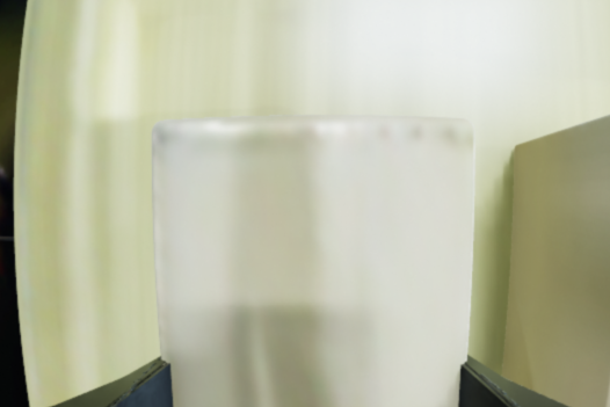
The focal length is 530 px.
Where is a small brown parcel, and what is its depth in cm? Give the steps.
Location: (285, 346)
Edge pixels: (161, 354), (467, 354)
Apparent span = 467 - 161 = 306 px
Actual span ~ 7.5 cm
Distance from the camera = focal length * actual span / apparent span = 530 * 7.5 / 306 = 13.0 cm
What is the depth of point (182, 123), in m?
0.115
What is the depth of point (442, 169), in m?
0.117
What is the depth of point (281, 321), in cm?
12.3
